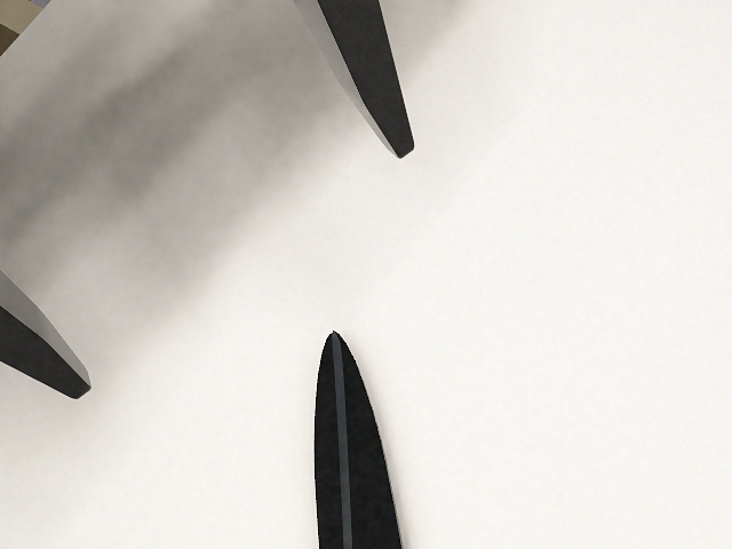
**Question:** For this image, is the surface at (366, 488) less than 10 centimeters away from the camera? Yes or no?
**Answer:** no

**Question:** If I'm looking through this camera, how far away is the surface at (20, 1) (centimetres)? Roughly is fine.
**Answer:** 49 centimeters

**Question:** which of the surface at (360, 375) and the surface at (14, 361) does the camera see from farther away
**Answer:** the surface at (360, 375)

